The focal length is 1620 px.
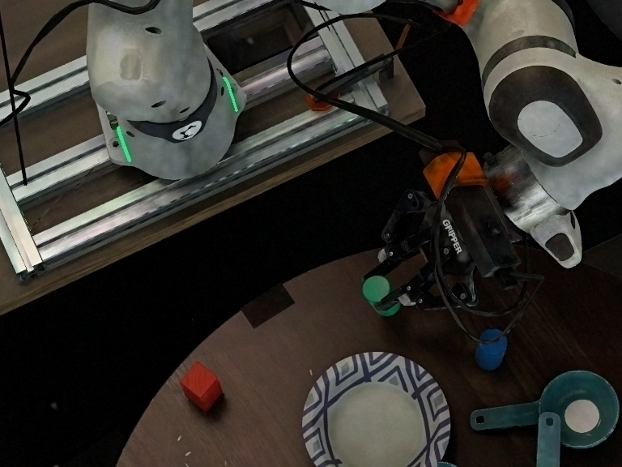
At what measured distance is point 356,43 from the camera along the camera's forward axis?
2.13 meters

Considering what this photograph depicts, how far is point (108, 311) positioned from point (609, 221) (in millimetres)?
912

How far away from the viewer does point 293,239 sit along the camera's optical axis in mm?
2924

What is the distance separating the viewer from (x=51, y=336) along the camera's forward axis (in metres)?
2.87

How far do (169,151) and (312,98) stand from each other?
20.3 centimetres

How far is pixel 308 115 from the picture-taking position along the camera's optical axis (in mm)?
2060

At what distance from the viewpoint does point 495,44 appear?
1.51m

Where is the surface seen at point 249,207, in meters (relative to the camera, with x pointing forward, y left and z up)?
(2.947, 0.111, 0.046)

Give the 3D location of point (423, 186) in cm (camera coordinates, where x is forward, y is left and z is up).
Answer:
(295.4, -20.6, 8.5)

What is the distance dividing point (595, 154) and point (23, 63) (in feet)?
1.84

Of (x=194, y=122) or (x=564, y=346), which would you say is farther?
(x=194, y=122)

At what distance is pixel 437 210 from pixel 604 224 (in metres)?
1.48

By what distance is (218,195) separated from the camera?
2069mm

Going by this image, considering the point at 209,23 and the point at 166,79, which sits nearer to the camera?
the point at 166,79

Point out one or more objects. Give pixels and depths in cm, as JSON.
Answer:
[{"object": "red block", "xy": [210, 387], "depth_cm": 166.2}, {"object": "teal measuring cup", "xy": [588, 420], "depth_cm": 169.3}]

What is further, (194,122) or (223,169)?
(223,169)

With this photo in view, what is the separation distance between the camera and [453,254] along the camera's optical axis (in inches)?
63.35

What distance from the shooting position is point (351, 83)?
2.05 meters
